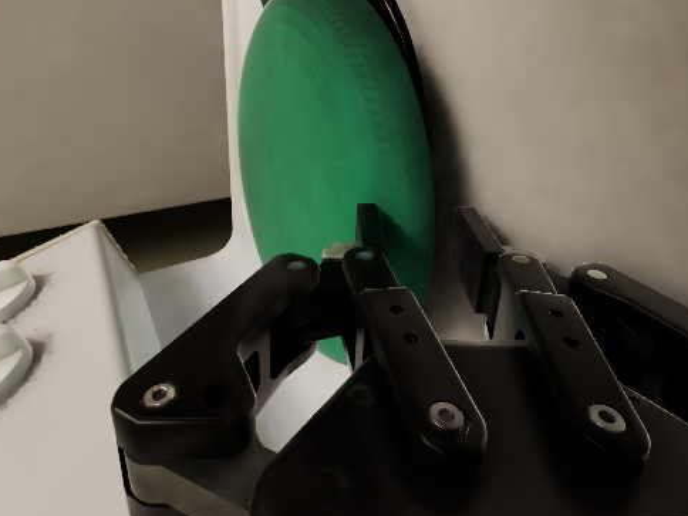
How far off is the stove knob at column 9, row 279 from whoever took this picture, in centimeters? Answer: Depth: 29.8 centimeters.
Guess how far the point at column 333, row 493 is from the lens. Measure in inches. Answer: I'd say 2.8 inches.
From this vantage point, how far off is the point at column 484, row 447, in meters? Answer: It's roughly 0.072 meters from the lens.
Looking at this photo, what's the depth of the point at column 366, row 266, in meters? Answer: About 0.118 meters from the camera.
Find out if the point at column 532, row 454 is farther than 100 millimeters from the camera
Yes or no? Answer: no
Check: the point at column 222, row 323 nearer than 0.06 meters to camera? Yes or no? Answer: no
